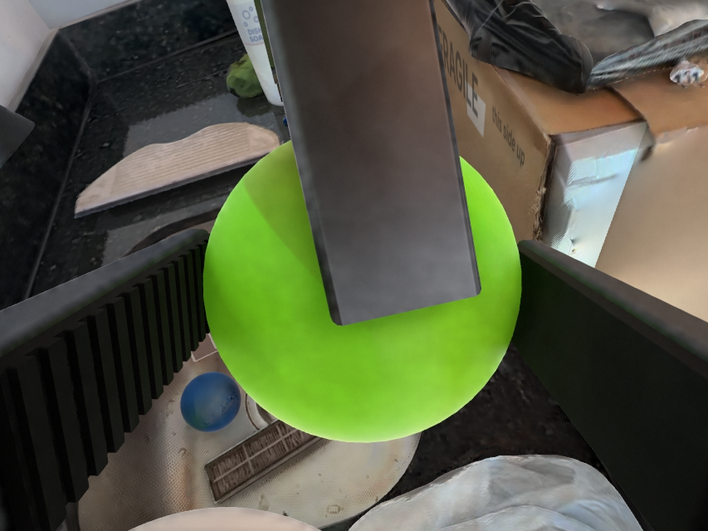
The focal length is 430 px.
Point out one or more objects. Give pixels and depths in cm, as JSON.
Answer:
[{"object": "black plastic sack", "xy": [511, 28], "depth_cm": 62.3}, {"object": "dark filter", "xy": [240, 457], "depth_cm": 49.8}, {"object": "beige curved block", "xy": [125, 187], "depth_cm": 58.0}, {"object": "blue ball", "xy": [205, 401], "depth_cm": 48.8}]

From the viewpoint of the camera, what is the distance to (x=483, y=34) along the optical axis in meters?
0.665

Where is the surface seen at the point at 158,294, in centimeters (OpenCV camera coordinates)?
(-3.2, 0.5, 7.0)

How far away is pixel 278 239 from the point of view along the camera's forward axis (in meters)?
0.071

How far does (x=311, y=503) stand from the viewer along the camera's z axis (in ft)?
1.517

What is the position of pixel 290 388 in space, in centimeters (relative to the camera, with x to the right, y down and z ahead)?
(-1.1, 2.1, 7.4)

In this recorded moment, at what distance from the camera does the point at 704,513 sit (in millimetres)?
43

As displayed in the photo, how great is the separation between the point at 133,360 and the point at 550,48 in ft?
2.201

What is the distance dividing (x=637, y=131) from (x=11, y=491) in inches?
27.01

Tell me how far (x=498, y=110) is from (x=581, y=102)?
14.8 cm

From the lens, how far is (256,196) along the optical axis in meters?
0.077

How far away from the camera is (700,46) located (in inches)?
21.22

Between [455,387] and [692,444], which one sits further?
[455,387]

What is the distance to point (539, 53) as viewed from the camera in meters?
0.595

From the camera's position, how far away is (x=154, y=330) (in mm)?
69

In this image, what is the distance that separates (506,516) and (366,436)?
0.210 metres

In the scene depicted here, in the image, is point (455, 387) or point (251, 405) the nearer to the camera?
point (455, 387)

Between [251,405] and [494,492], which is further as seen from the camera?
[251,405]
